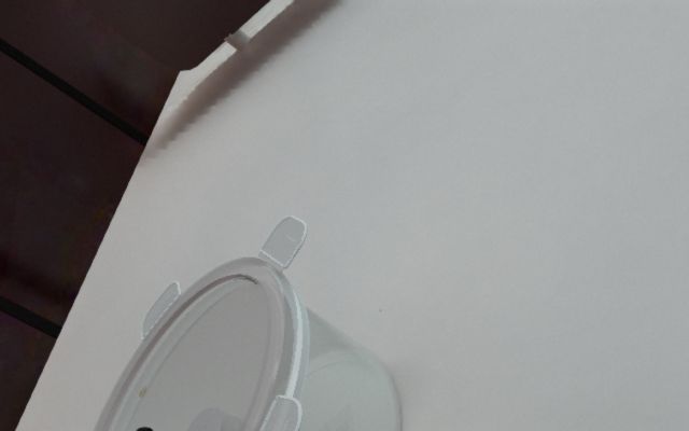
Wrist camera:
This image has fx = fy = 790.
The 3D distance between the spot at pixel 600,349 and the spot at pixel 208,212 comes to 48.8cm.
The 3D distance between the spot at pixel 252,103 and the spot at pixel 353,21 comes to 15.4cm.
The 3D distance between the spot at pixel 483,100 and the spot at pixel 545,119 comes to 6.3cm.
Depth-wise, of the spot at pixel 483,100 and the spot at pixel 195,70, the nearer is the spot at pixel 483,100.
The front-to-back separation from the spot at pixel 600,349 back to the spot at pixel 545,119 is 10.8cm.
In this image, the depth of the spot at pixel 353,21 is roughly 71.5cm.
The distance between the lens and the spot at pixel 208,212 is 73.3cm.
The distance between the lens and the spot at pixel 252,103 is 81.1cm.
